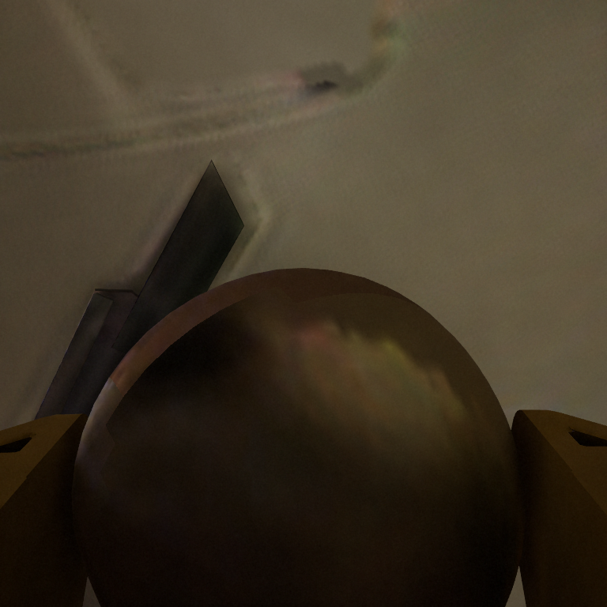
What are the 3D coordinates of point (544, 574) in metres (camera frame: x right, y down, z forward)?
(0.030, 0.034, 0.082)

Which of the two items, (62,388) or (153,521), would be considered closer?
(153,521)

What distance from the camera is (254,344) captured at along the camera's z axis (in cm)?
7.5

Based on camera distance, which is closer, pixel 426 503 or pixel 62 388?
pixel 426 503

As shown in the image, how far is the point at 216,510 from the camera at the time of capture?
0.221 feet

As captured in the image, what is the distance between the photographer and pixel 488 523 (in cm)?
7.7

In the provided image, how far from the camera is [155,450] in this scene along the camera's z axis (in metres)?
0.071

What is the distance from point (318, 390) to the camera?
0.236 ft

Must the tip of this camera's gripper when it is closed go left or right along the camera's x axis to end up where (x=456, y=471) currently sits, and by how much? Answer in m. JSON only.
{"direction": "right", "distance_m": 0.017}

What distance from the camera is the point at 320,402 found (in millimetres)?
71

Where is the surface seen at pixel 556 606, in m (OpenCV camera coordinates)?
(0.030, 0.036, 0.078)

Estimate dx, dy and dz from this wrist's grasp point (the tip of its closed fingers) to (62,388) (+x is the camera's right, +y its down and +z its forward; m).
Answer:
(-0.070, 0.006, 0.093)

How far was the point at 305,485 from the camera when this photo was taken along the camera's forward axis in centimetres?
6.8

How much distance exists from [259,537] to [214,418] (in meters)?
0.013

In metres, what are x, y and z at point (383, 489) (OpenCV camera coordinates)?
(0.009, 0.020, 0.070)

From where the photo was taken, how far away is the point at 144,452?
7.1cm

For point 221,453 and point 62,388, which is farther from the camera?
point 62,388

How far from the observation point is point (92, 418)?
0.265ft

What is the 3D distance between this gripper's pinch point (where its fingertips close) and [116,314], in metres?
0.108

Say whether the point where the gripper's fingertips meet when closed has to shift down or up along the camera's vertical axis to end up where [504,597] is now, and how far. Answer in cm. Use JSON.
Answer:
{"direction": "down", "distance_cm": 1.8}

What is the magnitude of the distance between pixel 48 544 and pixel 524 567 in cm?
6.3

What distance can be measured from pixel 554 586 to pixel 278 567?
1.40 inches

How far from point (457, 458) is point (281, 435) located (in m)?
0.021
